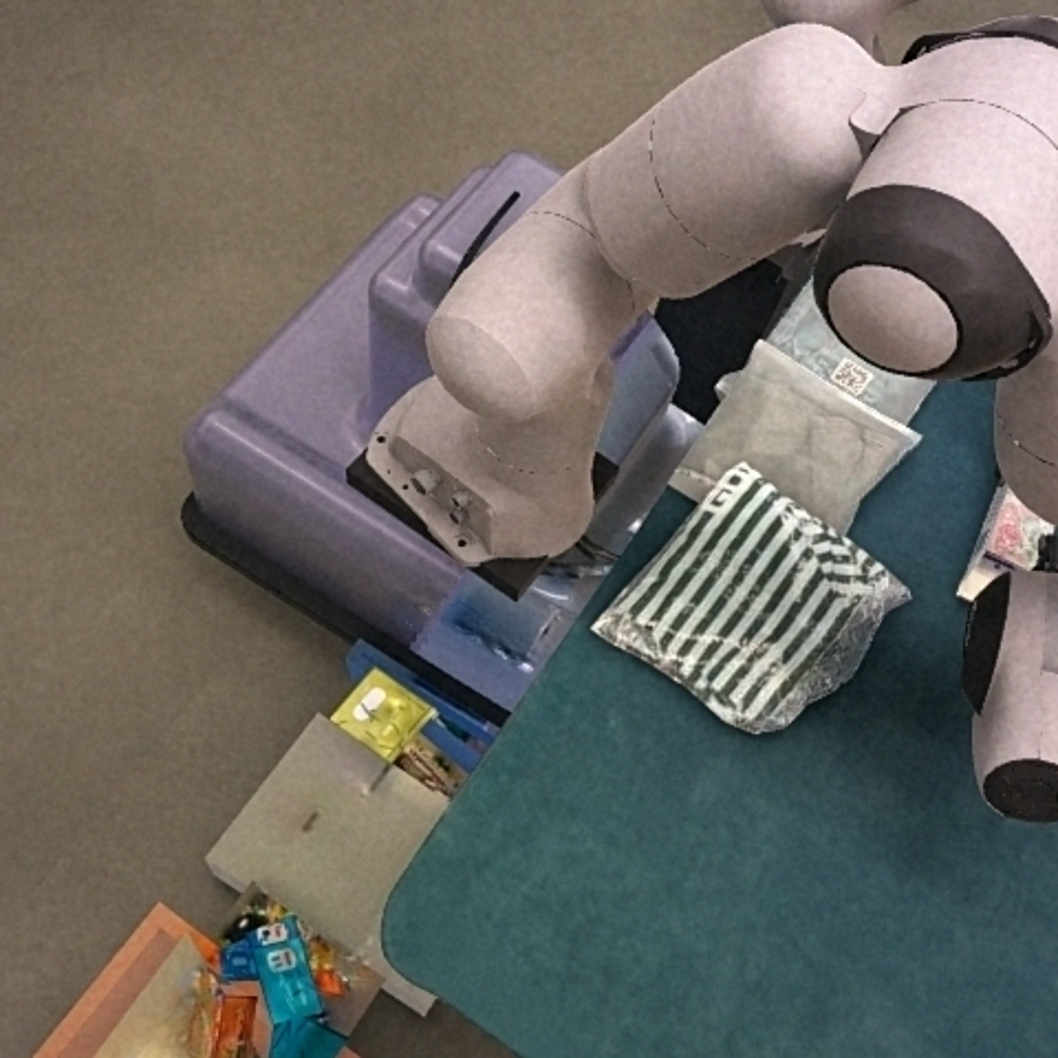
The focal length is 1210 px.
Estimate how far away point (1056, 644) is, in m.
0.854
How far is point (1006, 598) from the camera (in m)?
0.874
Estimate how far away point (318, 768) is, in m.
1.658
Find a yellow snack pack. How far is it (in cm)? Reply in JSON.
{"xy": [366, 717], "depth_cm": 159.3}
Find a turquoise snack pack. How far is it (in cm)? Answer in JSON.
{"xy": [287, 975], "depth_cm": 146.2}
